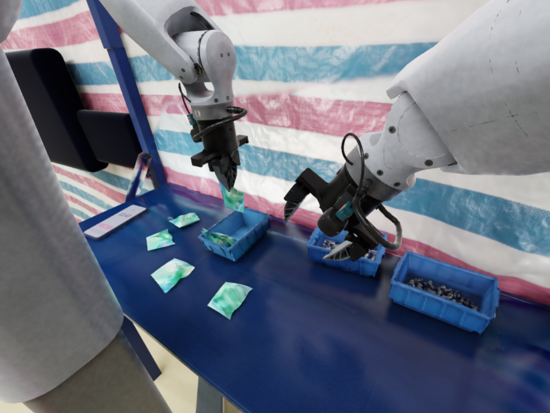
1. Distance from the green bag at (233, 295) to the phone at (101, 230)?
47.0 cm
2. Distance from the blue bin at (481, 283) to the surface at (395, 132)?
37.1 cm
3. Distance from the surface at (416, 107) to the surface at (394, 318)?
35.7 cm
4. Distance from the surface at (539, 325) to the surface at (459, 289)?
11.4 cm
